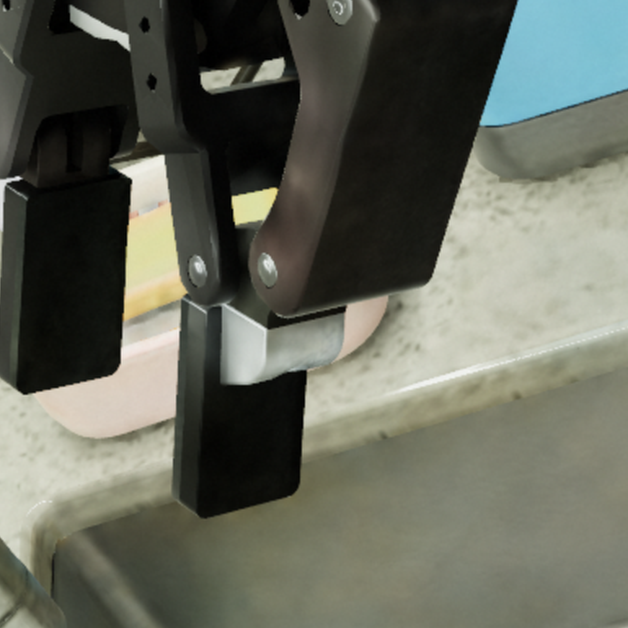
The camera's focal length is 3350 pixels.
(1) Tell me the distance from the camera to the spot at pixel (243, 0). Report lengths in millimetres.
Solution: 509 millimetres
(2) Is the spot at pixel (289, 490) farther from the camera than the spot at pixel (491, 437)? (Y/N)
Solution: N
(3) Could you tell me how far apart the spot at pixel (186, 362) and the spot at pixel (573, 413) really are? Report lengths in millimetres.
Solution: 581 millimetres
